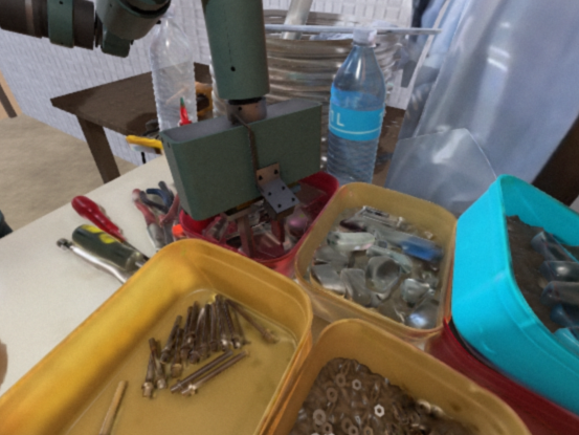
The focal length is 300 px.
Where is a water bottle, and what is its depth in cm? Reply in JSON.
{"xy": [362, 116], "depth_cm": 42.8}
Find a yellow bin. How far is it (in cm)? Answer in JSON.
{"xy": [497, 432], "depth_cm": 22.6}
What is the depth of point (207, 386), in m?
0.253
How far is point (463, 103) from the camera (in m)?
0.421
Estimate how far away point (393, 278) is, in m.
0.302
